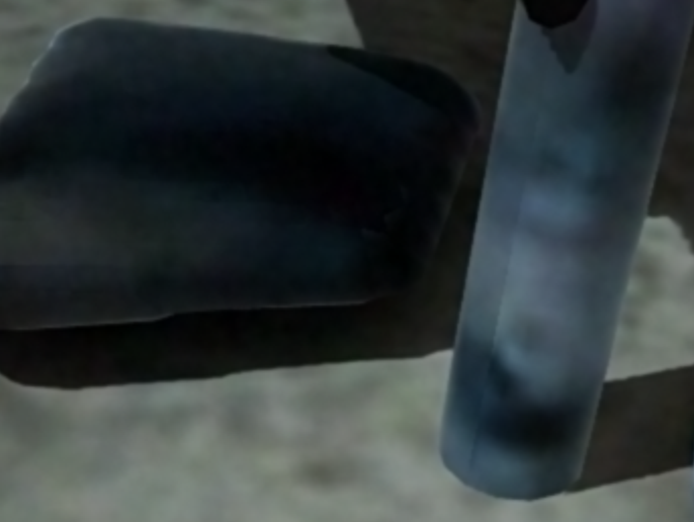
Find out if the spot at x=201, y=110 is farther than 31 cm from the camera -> no
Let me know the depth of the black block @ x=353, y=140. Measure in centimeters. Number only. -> 15.6
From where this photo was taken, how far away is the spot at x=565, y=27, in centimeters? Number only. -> 11.7
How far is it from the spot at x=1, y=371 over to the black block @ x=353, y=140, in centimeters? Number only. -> 3.8
